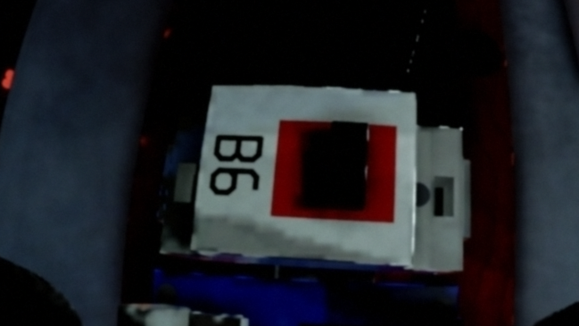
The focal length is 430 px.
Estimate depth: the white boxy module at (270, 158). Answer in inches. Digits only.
3.3
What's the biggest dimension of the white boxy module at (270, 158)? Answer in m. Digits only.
0.077
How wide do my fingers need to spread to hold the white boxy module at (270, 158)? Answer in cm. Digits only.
3.7
